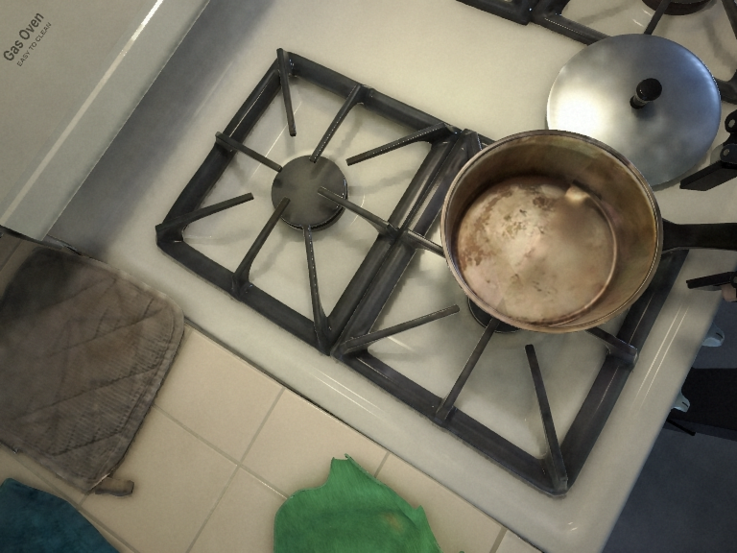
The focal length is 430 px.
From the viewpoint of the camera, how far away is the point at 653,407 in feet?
1.211

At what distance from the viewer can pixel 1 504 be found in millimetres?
404

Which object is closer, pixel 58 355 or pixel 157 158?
pixel 58 355

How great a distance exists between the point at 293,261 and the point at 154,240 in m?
0.149

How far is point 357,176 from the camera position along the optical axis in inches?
18.96

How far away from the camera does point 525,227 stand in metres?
0.385

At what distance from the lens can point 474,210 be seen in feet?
1.294

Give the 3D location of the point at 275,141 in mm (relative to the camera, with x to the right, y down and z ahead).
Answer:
(-108, -157, 504)

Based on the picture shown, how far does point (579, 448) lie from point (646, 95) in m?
0.308

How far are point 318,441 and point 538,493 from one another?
7.70 inches

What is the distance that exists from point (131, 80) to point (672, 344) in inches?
19.96

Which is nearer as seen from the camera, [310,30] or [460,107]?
[460,107]

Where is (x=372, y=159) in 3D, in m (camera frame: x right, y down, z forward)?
(0.005, -0.130, 0.486)

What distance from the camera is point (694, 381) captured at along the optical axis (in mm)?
766

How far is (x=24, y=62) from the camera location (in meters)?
0.297

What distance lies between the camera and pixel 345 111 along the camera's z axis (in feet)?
1.441

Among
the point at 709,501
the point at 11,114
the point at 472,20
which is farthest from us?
the point at 709,501
